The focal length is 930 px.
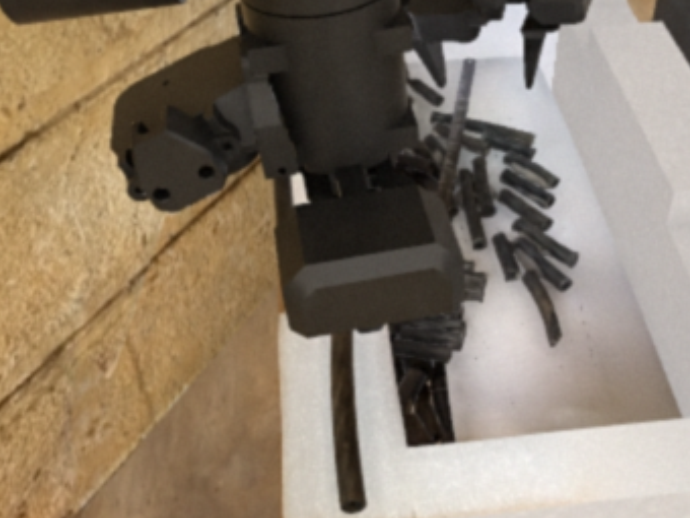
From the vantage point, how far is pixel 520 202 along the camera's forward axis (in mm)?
711

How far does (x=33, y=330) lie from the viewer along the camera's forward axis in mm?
823

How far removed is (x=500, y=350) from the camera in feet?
2.025

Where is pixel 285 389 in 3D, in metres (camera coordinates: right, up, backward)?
(-0.029, -0.064, -0.461)

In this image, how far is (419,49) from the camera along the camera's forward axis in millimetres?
773

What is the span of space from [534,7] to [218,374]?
60.6 centimetres

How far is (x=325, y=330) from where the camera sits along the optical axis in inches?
12.34

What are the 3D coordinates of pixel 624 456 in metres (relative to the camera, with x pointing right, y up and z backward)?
(0.130, -0.091, -0.423)

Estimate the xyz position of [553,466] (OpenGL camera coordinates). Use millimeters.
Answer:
(96, -95, -421)

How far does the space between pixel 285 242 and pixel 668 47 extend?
0.469m

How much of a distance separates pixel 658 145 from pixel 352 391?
0.933 ft

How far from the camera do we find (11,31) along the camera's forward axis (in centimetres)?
69.8

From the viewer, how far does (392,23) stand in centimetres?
32.4

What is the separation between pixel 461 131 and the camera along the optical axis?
2.569ft

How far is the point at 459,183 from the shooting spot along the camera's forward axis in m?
0.733
